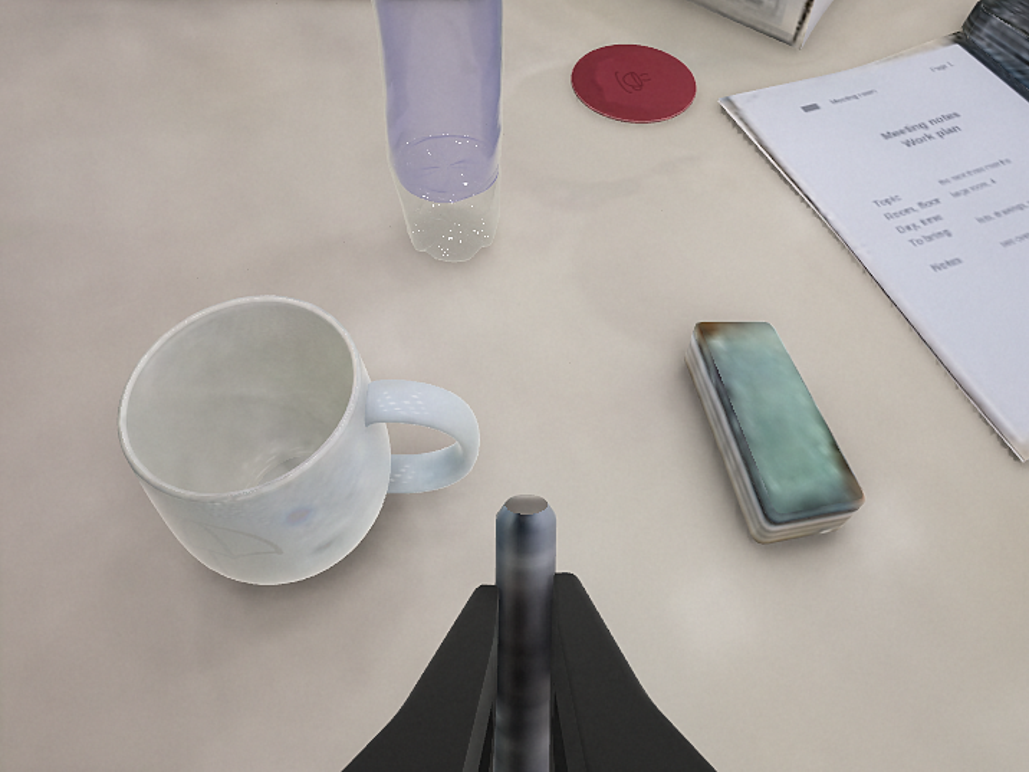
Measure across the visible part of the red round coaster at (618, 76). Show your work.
Real size ≈ 8.9 cm
Edges: (571, 84), (695, 84)
Size in pixels = 695 − 571 = 124 px
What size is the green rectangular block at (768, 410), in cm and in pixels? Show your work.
Real size ≈ 10.6 cm
Edges: (734, 320), (815, 534)
Size in pixels = √((815 − 734)² + (534 − 320)²) = 229 px
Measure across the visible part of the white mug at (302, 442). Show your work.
Real size ≈ 10.6 cm
Edges: (211, 306), (364, 535)
Size in pixels = √((364 − 211)² + (535 − 306)²) = 275 px
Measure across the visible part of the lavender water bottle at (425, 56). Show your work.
Real size ≈ 5.6 cm
Edges: (379, 57), (504, 55)
Size in pixels = √((504 − 379)² + (57 − 55)²) = 125 px
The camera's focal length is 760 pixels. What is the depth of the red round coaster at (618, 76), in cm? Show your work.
Depth = focal length × real size / size in pixels = 760 × 8.9 / 124 = 54.5 cm
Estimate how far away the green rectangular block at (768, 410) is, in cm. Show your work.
Depth = focal length × real size / size in pixels = 760 × 10.6 / 229 = 35.2 cm
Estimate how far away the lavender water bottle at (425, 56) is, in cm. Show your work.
Depth = focal length × real size / size in pixels = 760 × 5.6 / 125 = 34.0 cm
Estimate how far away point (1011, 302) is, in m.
0.43
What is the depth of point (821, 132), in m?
0.52
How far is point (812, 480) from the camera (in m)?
0.33
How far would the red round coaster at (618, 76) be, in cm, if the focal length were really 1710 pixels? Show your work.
Depth = focal length × real size / size in pixels = 1710 × 8.9 / 124 = 122.7 cm
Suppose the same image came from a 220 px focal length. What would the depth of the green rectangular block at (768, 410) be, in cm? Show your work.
Depth = focal length × real size / size in pixels = 220 × 10.6 / 229 = 10.2 cm
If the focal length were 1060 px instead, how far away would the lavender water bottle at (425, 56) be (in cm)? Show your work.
Depth = focal length × real size / size in pixels = 1060 × 5.6 / 125 = 47.5 cm
